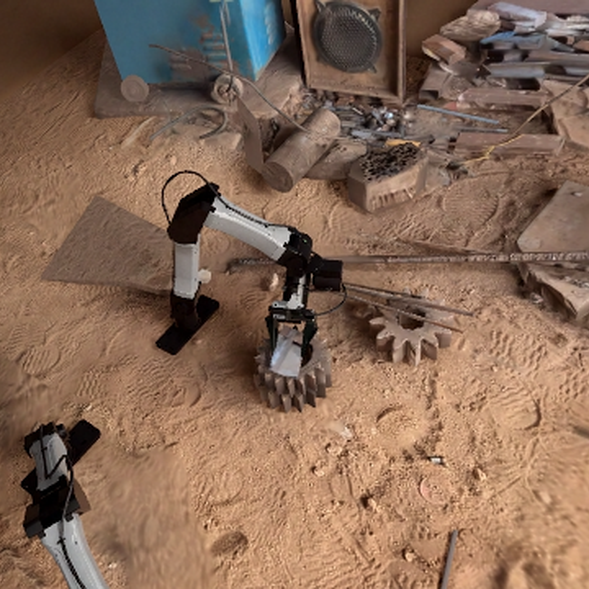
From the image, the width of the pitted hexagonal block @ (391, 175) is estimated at 0.7 ft.
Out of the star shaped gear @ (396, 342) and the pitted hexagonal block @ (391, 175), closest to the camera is the star shaped gear.
